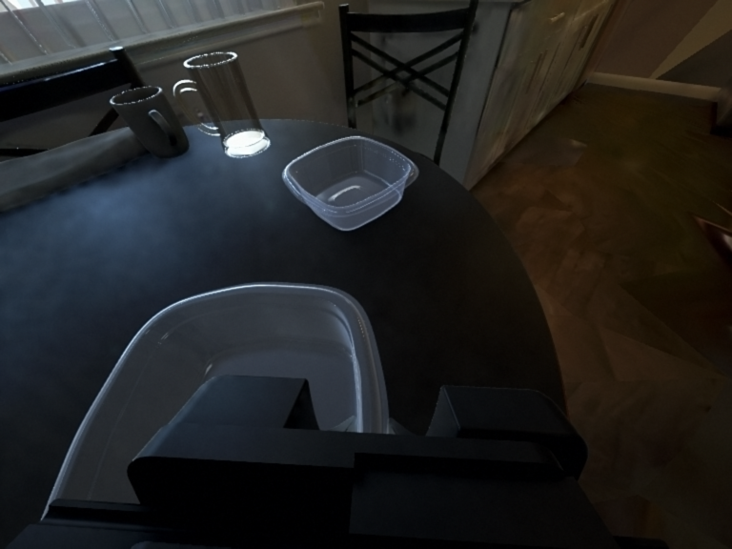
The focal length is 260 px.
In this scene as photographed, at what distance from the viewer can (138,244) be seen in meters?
0.390

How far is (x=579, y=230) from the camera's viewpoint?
1.363m

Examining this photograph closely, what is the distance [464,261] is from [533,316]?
98 millimetres

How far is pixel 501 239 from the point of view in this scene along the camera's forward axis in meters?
0.349

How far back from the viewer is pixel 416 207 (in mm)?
402

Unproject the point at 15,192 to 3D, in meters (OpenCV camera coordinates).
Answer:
(-0.626, -0.147, 0.459)

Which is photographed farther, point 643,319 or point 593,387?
point 643,319

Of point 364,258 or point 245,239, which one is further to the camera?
point 245,239

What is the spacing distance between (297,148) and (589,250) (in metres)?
1.460

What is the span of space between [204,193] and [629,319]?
59.81 inches

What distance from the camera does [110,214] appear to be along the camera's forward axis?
0.441 meters

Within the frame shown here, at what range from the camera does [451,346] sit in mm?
263

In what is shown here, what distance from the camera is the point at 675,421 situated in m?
0.827

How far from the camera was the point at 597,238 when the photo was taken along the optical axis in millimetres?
1320

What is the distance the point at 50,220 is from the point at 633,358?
166.7 cm

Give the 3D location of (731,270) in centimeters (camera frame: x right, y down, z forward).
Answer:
(165.0, -1.9, 115.9)

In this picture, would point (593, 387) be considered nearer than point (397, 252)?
No
